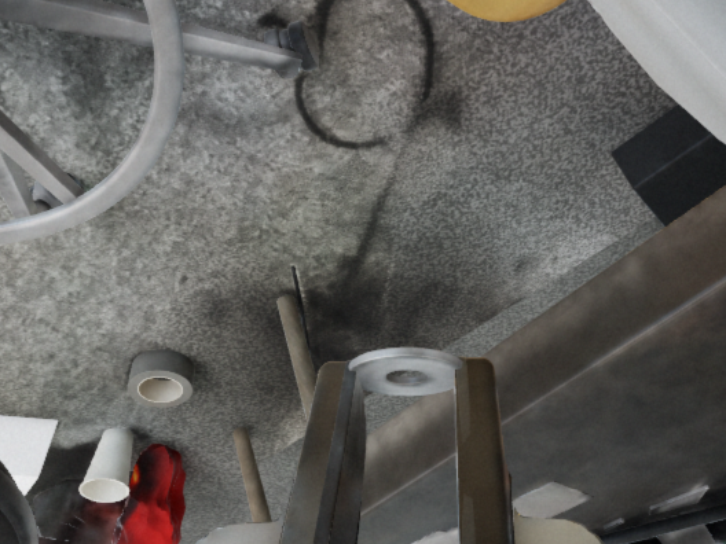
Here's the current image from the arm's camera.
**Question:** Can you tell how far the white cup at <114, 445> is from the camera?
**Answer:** 1.425 m

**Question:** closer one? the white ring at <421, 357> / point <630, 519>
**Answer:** the white ring at <421, 357>

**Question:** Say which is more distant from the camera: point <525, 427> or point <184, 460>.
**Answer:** point <184, 460>

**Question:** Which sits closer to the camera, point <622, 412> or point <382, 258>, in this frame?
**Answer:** point <622, 412>

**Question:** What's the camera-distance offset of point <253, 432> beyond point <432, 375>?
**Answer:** 1.403 m

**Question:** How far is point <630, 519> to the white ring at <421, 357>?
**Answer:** 0.166 m

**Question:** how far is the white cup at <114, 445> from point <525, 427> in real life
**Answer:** 1.389 m

